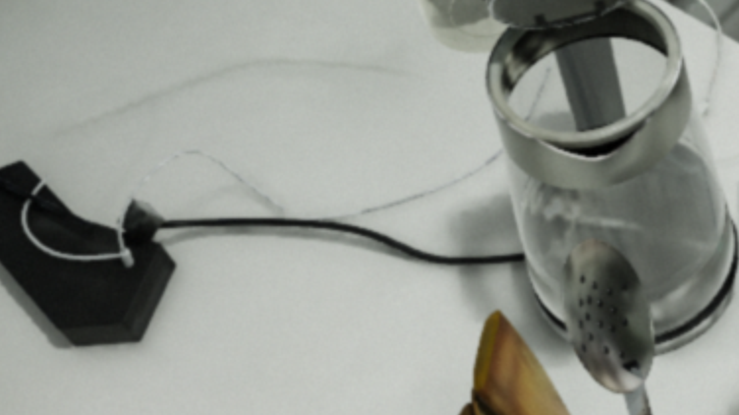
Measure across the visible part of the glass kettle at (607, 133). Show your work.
Actual span ≈ 12.6 cm
Endpoints: (505, 159), (699, 110)
Span in pixels = √((699 - 505)² + (159 - 110)²) = 200 px
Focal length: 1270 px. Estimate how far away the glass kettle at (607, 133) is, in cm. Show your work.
Depth = focal length · actual span / span in pixels = 1270 · 12.6 / 200 = 80.0 cm
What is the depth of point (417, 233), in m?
1.016
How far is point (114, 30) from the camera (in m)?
1.245
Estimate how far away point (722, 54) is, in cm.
107.1
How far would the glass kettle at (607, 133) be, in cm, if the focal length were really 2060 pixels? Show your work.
Depth = focal length · actual span / span in pixels = 2060 · 12.6 / 200 = 129.8 cm
